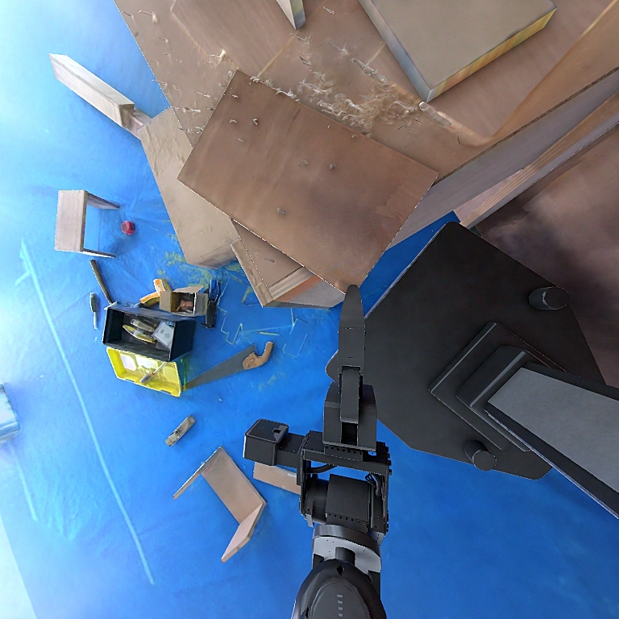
1. The hand saw at (235, 363) — depth? Write numbers in words.
one thousand seventy-six millimetres
2. How far is the surface at (237, 558) from the timber at (124, 105)? Write numbers in words.
two thousand three hundred fifty-one millimetres
3. Depth estimate for the timber at (124, 105), please. Write numbers in words.
one thousand one hundred twenty-nine millimetres
4. How far off is the surface at (339, 270) from whoever took this picture? Write numbers in words.
two hundred fifty-seven millimetres
5. How far is the hand saw at (235, 363) to the low wooden stool at (69, 241)? Write numbers in words.
one thousand thirty-one millimetres
6. the surface at (189, 463) further from lens than the surface at (263, 181)
Write 1 for yes and 0 for no.
1
